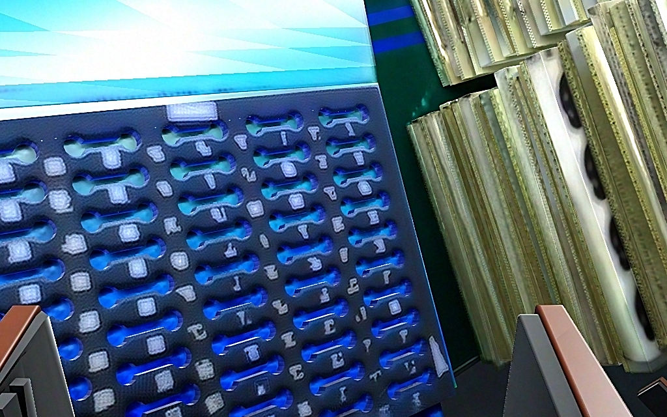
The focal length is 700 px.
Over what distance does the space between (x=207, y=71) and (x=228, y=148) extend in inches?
2.12

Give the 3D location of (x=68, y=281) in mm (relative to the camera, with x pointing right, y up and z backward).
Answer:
(-147, -40, -389)

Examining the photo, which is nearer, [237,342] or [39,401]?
[39,401]

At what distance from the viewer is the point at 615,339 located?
2.368 ft

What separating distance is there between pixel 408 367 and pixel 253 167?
0.181m

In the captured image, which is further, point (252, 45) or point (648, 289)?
point (648, 289)

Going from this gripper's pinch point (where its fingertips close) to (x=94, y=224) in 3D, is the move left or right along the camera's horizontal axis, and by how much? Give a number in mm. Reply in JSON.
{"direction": "left", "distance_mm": 132}

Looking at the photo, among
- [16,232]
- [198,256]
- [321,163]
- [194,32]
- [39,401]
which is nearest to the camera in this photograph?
[39,401]

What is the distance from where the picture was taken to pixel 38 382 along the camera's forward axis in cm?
10.5

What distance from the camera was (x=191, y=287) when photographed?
42.8 cm

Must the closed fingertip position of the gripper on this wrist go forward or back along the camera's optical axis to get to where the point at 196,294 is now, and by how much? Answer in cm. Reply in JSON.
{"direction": "forward", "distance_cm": 31.2}

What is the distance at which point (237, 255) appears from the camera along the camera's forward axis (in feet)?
1.472

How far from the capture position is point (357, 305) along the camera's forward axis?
0.491m

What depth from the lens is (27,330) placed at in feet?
0.349

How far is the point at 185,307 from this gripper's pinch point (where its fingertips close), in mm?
319

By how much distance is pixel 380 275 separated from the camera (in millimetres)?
508

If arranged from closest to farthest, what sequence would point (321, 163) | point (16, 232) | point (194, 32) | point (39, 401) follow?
point (39, 401), point (16, 232), point (194, 32), point (321, 163)

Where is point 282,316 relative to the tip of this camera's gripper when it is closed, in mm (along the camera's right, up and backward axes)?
(-26, -43, -341)

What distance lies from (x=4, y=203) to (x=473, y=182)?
0.600m

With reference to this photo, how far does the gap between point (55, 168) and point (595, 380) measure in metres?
0.360

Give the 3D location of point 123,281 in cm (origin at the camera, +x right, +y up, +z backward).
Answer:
(-12.1, -4.2, -40.6)

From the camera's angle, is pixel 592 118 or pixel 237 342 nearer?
pixel 237 342

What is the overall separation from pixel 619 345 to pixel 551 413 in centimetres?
68.9

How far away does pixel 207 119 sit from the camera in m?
0.454

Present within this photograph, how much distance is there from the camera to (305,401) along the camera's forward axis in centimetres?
45.5

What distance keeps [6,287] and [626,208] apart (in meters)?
0.582

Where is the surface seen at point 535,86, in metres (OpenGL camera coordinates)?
(0.205, 0.124, -0.715)
